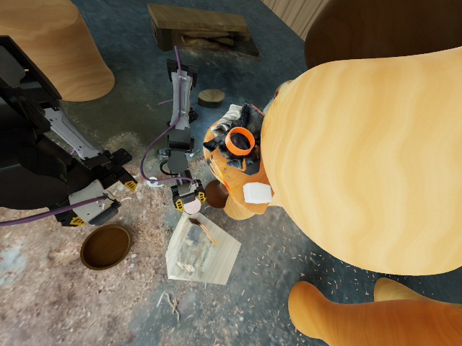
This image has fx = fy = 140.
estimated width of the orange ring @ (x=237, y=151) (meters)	0.062
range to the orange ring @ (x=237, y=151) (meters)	0.297
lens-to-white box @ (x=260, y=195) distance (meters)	0.295
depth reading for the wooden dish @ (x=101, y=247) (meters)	0.539
